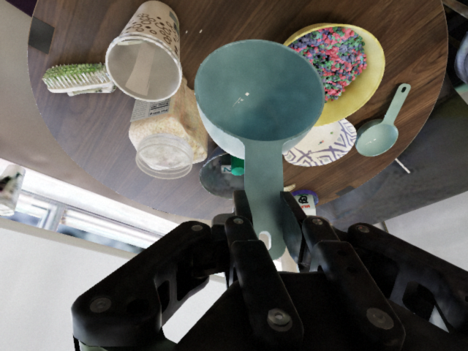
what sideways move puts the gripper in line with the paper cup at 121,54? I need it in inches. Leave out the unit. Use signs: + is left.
5.8
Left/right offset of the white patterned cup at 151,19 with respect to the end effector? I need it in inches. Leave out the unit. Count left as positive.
4.0
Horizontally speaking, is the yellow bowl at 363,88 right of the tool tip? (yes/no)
Yes.
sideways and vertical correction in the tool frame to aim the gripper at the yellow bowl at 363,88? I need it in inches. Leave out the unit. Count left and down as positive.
(-8.2, -2.3)
